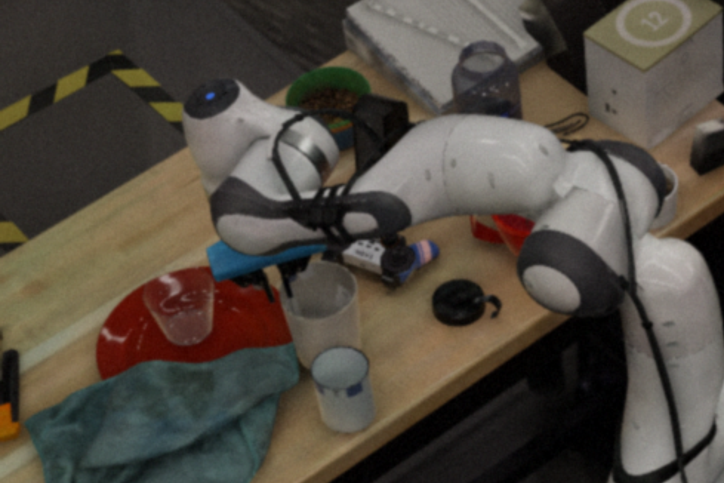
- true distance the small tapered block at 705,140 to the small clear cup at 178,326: 0.7 m
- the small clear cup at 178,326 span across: 0.1 m
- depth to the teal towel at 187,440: 3.0 m
